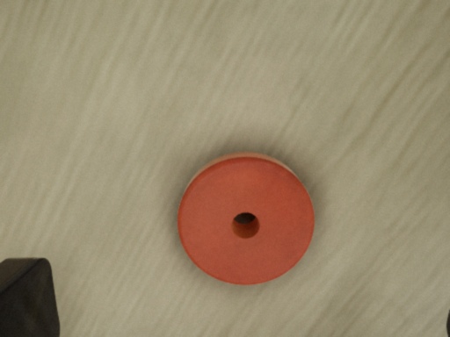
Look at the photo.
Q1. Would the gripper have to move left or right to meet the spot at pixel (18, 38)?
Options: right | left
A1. left

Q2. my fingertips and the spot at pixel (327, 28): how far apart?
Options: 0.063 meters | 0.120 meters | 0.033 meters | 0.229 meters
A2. 0.063 meters

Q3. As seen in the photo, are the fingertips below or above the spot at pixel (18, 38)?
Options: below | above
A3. below

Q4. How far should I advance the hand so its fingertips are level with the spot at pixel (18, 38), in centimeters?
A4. 1.9 centimeters

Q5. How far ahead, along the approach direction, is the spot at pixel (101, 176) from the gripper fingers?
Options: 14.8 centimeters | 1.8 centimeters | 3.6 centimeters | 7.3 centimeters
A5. 1.8 centimeters

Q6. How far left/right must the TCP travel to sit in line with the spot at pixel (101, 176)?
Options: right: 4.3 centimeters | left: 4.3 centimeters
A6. left: 4.3 centimeters

